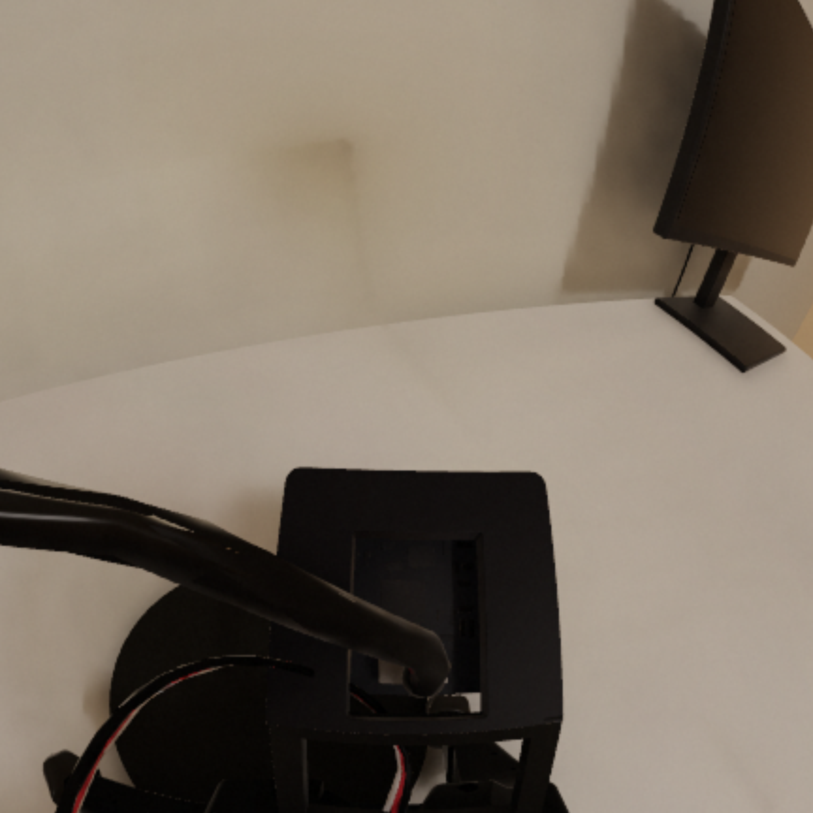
[request] Operator question: how far should I jog the arm left/right and up/down to center on the spot at (x=576, y=593)?
[reply] right 0.08 m, then up 0.03 m
[request] How much approach distance remains between the fingertips and the spot at (x=539, y=366)?
[reply] approximately 0.16 m
[request] How much distance separates the camera from the spot at (x=576, y=593)?
[reply] approximately 0.17 m
[request] sideways + vertical offset from gripper axis to the spot at (x=539, y=366)
[reply] right 0.11 m, then up 0.16 m
